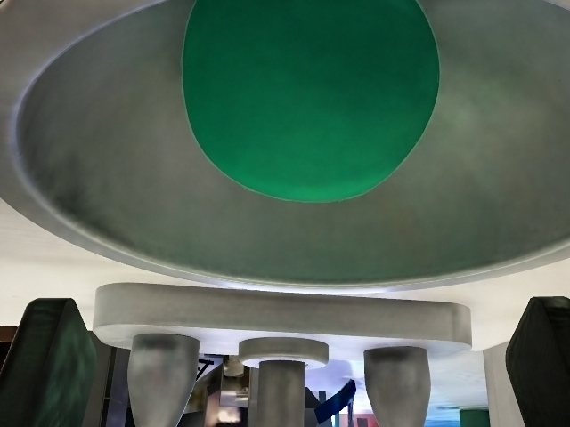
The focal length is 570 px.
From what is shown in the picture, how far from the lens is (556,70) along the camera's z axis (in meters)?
0.149

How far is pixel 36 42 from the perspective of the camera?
0.285 feet

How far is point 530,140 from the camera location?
0.168 m

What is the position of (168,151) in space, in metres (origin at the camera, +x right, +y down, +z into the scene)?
(-0.038, -0.020, 0.186)

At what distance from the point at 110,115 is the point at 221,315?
3.56 inches

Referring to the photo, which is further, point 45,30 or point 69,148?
point 69,148

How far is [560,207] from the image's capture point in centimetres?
16.2

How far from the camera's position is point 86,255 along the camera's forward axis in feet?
0.623

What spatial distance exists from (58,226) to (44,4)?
8.8cm

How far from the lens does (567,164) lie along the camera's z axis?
0.158 meters

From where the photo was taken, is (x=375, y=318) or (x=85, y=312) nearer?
(x=375, y=318)

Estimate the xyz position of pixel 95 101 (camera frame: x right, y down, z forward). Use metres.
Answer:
(-0.051, -0.030, 0.155)

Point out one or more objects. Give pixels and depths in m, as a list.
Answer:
- faucet handle (166, 370): 0.221 m

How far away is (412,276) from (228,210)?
68mm

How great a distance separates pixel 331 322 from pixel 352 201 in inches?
1.95

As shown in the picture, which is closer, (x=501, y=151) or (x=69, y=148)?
(x=69, y=148)

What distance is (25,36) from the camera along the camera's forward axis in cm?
8.6

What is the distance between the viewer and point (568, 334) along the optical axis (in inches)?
3.68
